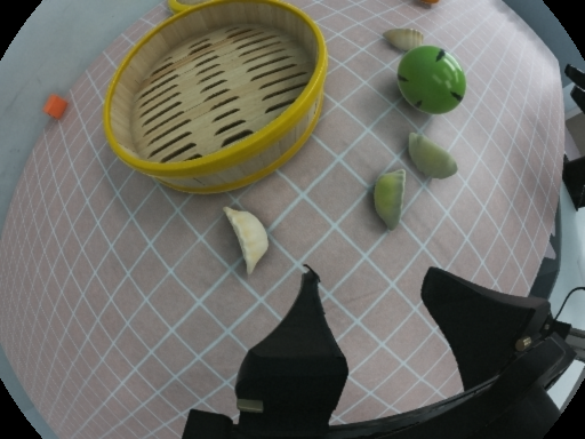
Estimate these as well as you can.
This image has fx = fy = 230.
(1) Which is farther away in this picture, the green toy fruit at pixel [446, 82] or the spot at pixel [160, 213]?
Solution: spot at pixel [160, 213]
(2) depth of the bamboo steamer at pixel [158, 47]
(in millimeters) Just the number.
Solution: 182
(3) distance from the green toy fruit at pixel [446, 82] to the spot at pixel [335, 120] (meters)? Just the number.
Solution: 0.116
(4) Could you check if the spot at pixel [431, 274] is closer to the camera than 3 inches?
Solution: no
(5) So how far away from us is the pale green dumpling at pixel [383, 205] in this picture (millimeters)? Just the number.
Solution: 185
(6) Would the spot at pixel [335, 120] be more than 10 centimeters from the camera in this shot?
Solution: yes
